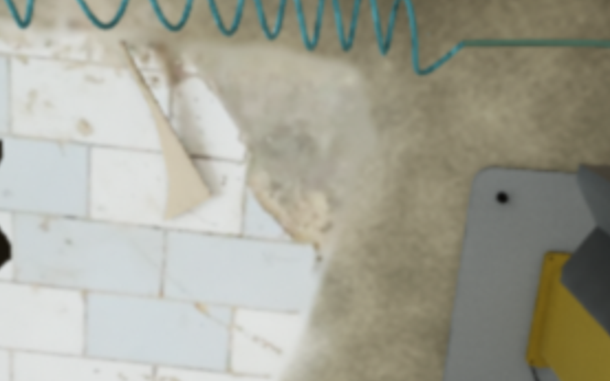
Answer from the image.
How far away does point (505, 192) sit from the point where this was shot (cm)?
108.8
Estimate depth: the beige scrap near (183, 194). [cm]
110.7
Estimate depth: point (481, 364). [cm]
116.0
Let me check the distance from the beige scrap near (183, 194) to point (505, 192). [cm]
49.5
